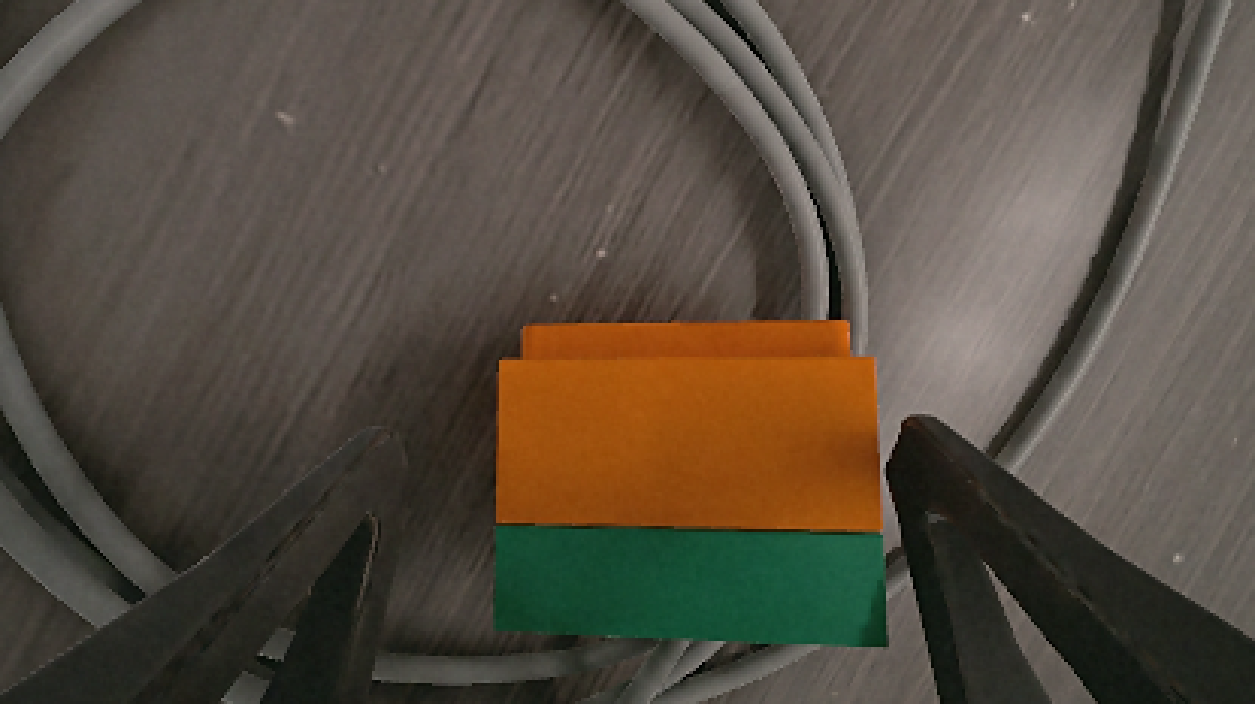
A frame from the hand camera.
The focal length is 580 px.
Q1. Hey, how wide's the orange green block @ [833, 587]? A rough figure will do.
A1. 2cm.

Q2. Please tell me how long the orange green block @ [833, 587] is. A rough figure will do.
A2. 6cm.

